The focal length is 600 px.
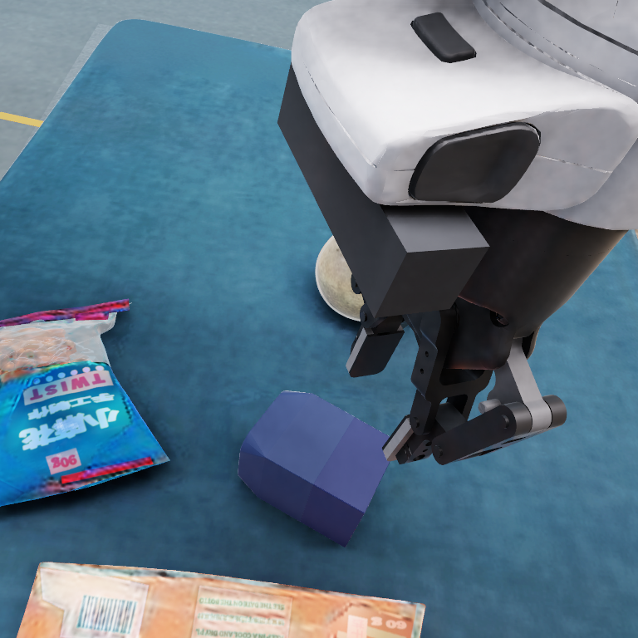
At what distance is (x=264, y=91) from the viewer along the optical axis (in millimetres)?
782

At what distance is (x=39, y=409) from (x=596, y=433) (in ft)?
1.49

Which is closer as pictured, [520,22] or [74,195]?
[520,22]

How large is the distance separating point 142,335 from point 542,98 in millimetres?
434

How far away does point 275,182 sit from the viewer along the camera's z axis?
67.1cm

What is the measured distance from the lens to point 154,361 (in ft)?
1.64

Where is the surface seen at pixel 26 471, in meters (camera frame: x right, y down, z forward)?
(-0.199, 0.104, 0.405)

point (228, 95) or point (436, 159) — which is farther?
point (228, 95)

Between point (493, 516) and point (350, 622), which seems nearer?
point (350, 622)

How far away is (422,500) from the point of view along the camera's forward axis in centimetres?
46.0

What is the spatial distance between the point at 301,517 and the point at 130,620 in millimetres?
135

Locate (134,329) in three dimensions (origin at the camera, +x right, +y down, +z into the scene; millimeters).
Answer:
(-160, 9, 519)

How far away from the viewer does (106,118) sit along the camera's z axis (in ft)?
2.29

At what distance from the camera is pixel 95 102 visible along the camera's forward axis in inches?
28.07

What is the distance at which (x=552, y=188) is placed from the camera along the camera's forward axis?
0.16m

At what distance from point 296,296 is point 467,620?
305 millimetres

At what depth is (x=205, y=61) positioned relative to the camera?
2.646ft
